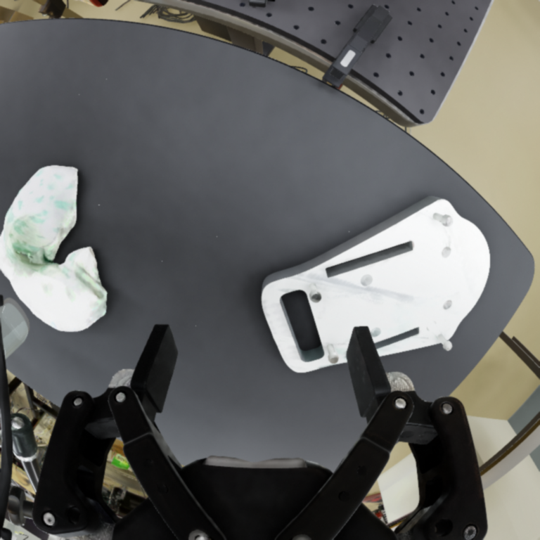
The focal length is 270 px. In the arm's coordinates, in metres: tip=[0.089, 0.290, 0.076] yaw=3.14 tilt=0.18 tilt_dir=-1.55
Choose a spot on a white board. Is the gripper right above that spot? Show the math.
White board: pixel (431, 306)
Where the gripper would land: (266, 242)
Gap right in the image ≈ 0.192 m
Gap up in the image ≈ -0.068 m
Image right, in the arm's axes = (cos(yaw), sin(yaw)) = (cos(3.14), sin(3.14)) = (-1.000, 0.002)
Image up, in the arm's axes = (-sin(yaw), cos(yaw)) = (-0.002, -1.000)
Move = gap right × image right + gap up × image up = 0.192 × (-1.000, 0.002) + (-0.068) × (-0.002, -1.000) = (-0.192, 0.068) m
Target = tip + move = (0.089, 0.290) + (-0.192, 0.068) = (-0.103, 0.358) m
Length of the move = √((-0.192)² + 0.068²) = 0.204 m
Lined up (within 0.02 m)? 0.204 ≥ 0.02, so no
